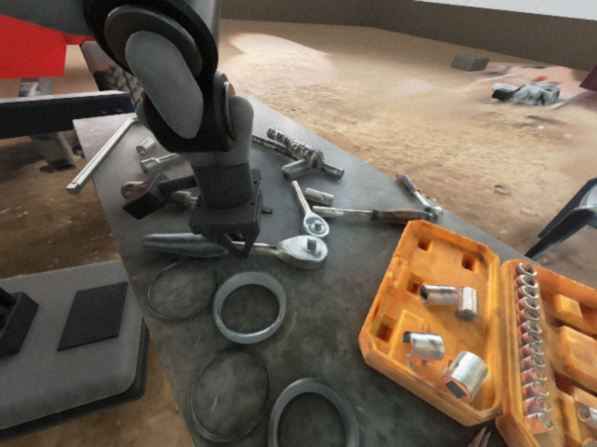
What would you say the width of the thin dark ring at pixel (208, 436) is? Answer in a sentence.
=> The thin dark ring at pixel (208, 436) is roughly 0.072 m across.
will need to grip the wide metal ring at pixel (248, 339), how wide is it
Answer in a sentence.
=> To grasp the wide metal ring at pixel (248, 339), the gripper must open about 0.079 m.
